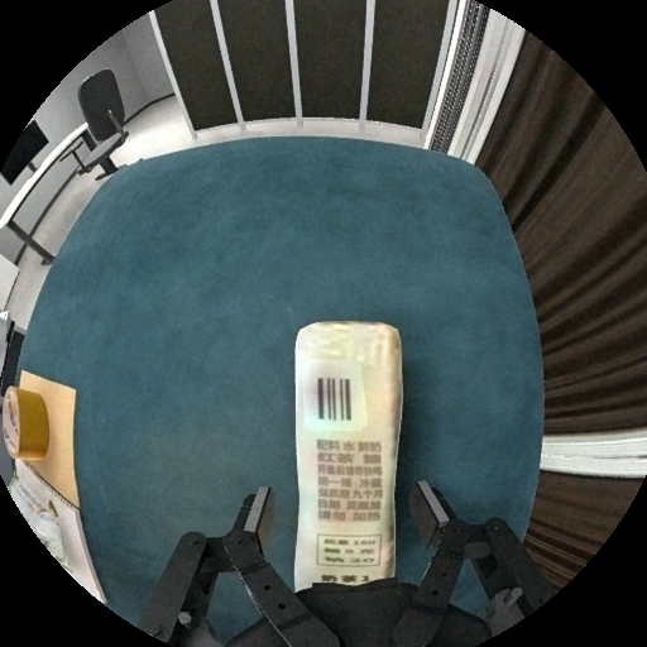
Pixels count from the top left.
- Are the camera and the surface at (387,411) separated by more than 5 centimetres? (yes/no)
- Yes.
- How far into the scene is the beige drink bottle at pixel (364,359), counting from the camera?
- Roughly 11.9 centimetres.
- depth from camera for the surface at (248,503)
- Roughly 10.0 centimetres.
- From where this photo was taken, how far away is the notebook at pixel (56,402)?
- Roughly 15.6 centimetres.
